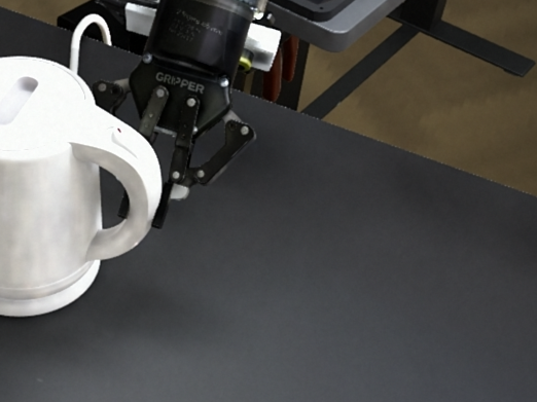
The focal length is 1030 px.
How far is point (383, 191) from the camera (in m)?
0.996
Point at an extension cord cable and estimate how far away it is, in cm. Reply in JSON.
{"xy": [105, 32], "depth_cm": 123.2}
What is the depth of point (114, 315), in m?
0.872
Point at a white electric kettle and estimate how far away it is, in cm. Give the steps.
Location: (3, 190)
Edge pixels: (22, 56), (69, 286)
Size in the image = sqrt((69 - 22)**2 + (286 - 56)**2) = 235 px
True size ~ 19.1 cm
Depth = focal length * true size / size in the image = 1030 * 19.1 / 235 = 83.7 cm
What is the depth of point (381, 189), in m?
0.998
